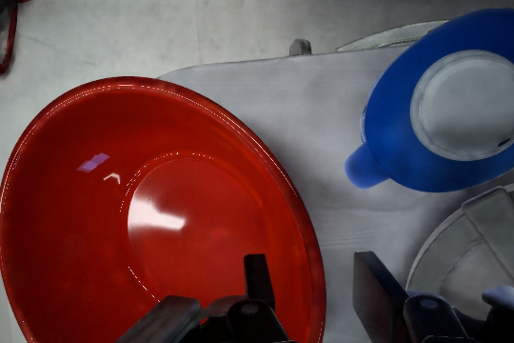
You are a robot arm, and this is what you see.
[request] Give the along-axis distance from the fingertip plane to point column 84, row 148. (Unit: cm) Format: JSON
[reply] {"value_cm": 7.0}
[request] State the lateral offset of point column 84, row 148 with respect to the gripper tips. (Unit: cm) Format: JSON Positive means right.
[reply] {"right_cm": -9.7}
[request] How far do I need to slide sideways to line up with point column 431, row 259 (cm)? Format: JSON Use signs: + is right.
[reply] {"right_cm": 6.3}
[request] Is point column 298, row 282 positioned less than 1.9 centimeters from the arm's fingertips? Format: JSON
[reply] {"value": false}
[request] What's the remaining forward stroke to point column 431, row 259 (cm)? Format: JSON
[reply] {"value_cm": 3.8}
